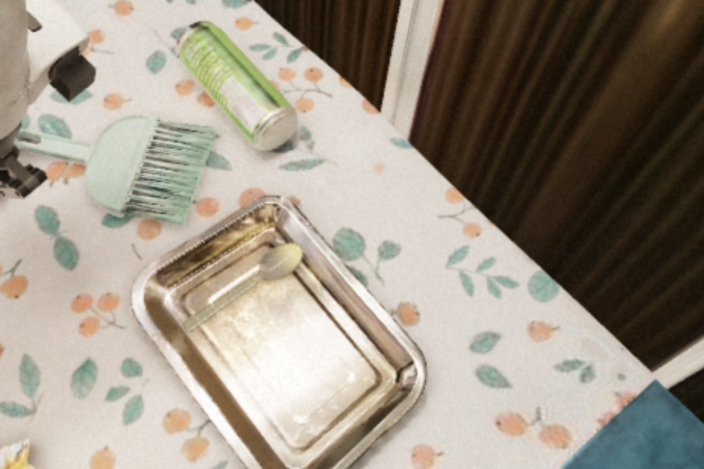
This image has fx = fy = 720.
[INFO] the metal tray span across (inches): 7.1
[INFO] object width the green drink can (inches): 2.2
[INFO] the green drink can long side (inches): 6.2
[INFO] the metal tray size along longest axis (inches): 9.9
[INFO] dist the green drink can located at column 270, row 108 to the grey spoon located at column 270, row 263 (inches): 6.1
[INFO] the grey spoon z-depth (inches): 27.3
